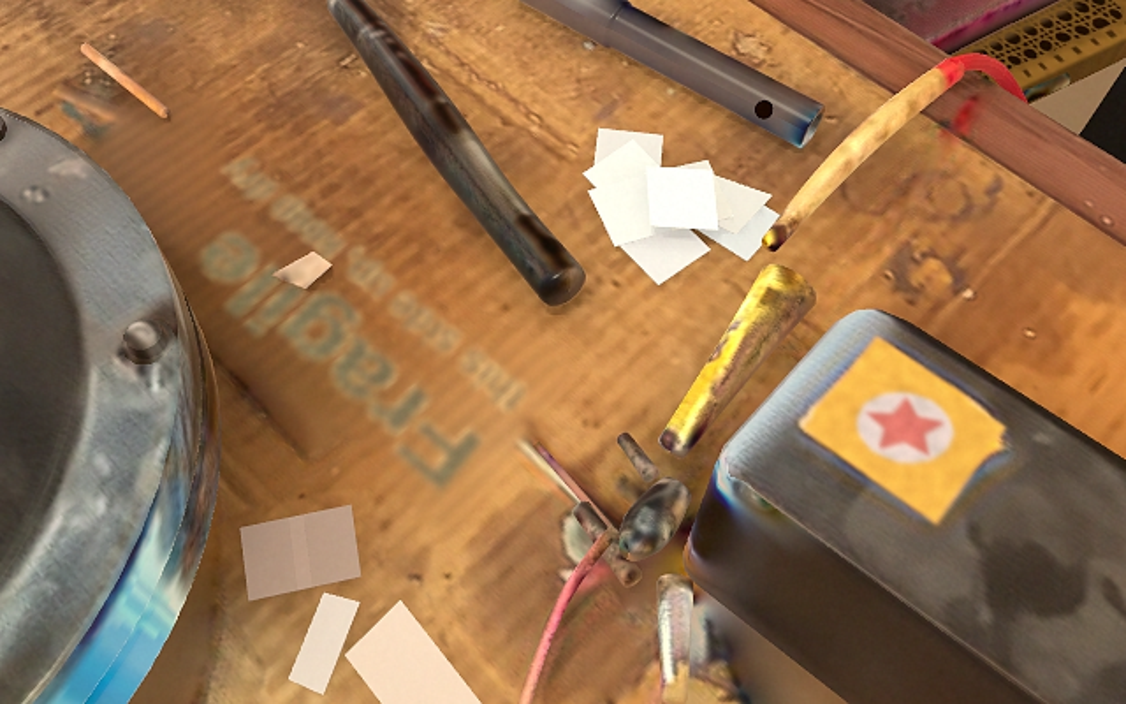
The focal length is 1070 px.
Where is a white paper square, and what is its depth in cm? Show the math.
Location: (678, 194)
Opposite edges: (647, 196), (715, 200)
Size in the image = sqrt((715 - 647)**2 + (200 - 196)**2) = 68 px
True size ~ 1.9 cm
Depth = focal length * true size / size in the image = 1070 * 1.9 / 68 = 29.9 cm
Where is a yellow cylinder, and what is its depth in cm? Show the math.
Location: (782, 287)
Opposite edges: (658, 443), (799, 274)
Size in the image = sqrt((799 - 658)**2 + (443 - 274)**2) = 220 px
True size ~ 5.4 cm
Depth = focal length * true size / size in the image = 1070 * 5.4 / 220 = 26.3 cm
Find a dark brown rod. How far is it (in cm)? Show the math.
Location: (468, 164)
Opposite edges: (432, 163), (473, 131)
Size in the image = sqrt((473 - 432)**2 + (163 - 131)**2) = 52 px
True size ~ 1.4 cm
Depth = focal length * true size / size in the image = 1070 * 1.4 / 52 = 28.8 cm
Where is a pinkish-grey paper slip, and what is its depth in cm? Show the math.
Location: (305, 539)
Opposite edges: (244, 564), (356, 541)
Size in the image = sqrt((356 - 244)**2 + (564 - 541)**2) = 114 px
True size ~ 2.6 cm
Depth = focal length * true size / size in the image = 1070 * 2.6 / 114 = 24.4 cm
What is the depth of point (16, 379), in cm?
19.7
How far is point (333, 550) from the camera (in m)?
0.25
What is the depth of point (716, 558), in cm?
23.1
